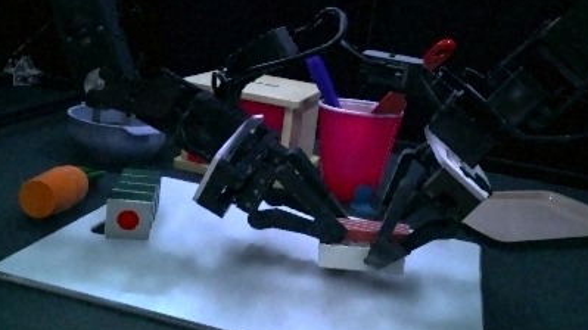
Compare the depth of the surface at (x=565, y=223) and the surface at (x=528, y=106). Which is farther?
1) the surface at (x=565, y=223)
2) the surface at (x=528, y=106)

1) the surface at (x=565, y=223)

Compare the depth of the sushi slice seen at (x=133, y=220) and the blue utensil seen at (x=326, y=86). Which is farther?
1) the blue utensil
2) the sushi slice

1) the blue utensil

Compare the depth of the surface at (x=292, y=61) and the rectangular tray seen at (x=546, y=211). Which is farther?
1) the rectangular tray seen at (x=546, y=211)
2) the surface at (x=292, y=61)

1) the rectangular tray seen at (x=546, y=211)

Compare the depth of the surface at (x=137, y=236) and the red utensil seen at (x=389, y=102). Which is farther?
1) the red utensil seen at (x=389, y=102)
2) the surface at (x=137, y=236)

1) the red utensil seen at (x=389, y=102)

Compare the depth of the surface at (x=395, y=280) and the surface at (x=378, y=145). Which is farther?
1) the surface at (x=395, y=280)
2) the surface at (x=378, y=145)

2) the surface at (x=378, y=145)

Measure the sushi slice seen at (x=133, y=220) to the surface at (x=528, y=106), straight line.
1) 180 millimetres
2) 330 millimetres

2) 330 millimetres

What's the z-distance of the orange toy carrot seen at (x=81, y=178) from the camera?
1) 1208 millimetres
2) 616 millimetres
3) 2368 millimetres

2) 616 millimetres

checking depth order, the pink container seen at (x=350, y=146) or the surface at (x=286, y=240) nearer the camera?
1) the pink container seen at (x=350, y=146)
2) the surface at (x=286, y=240)

2) the surface at (x=286, y=240)

